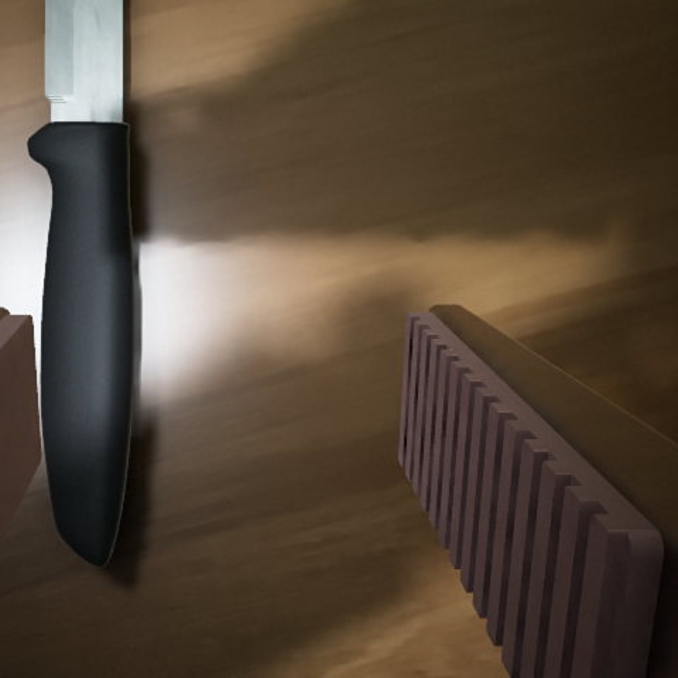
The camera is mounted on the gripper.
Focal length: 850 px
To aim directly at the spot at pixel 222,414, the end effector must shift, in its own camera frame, down.
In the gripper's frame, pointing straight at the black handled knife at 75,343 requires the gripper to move down.
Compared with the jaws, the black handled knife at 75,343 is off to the left.
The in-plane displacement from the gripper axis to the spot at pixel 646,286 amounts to 11.2 centimeters right and 1.2 centimeters down.
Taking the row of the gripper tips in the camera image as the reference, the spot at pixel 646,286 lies above it.
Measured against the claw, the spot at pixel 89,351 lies left.
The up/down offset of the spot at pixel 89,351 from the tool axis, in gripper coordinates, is 2.5 centimeters down.
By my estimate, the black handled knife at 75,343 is 21.0 centimeters from the camera.
